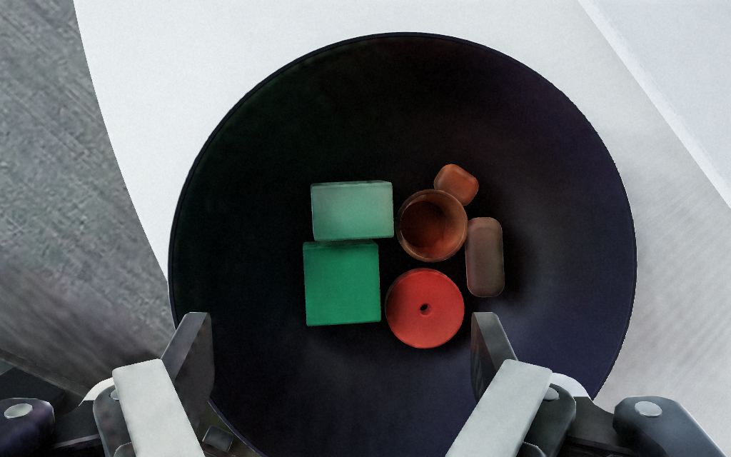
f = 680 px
**Could you work out the distance between the rounded oblong block at <484, 249> and the red disc at <445, 294>?**
Estimated: 2.8 cm.

**Could you estimate how far the rounded oblong block at <484, 249> is from the camera?**
That's 28.4 cm.

**Checking: how far is the orange toy cup at <430, 226> from my camera right now?**
Depth: 30.4 cm.

**How far does the pale green block at <370, 200> lie from the point of view of this shot?**
Roughly 27.1 cm.

**Compare the depth of pixel <581, 265> and pixel <178, 440>; which is closer to the camera?**
Pixel <178, 440> is closer to the camera.

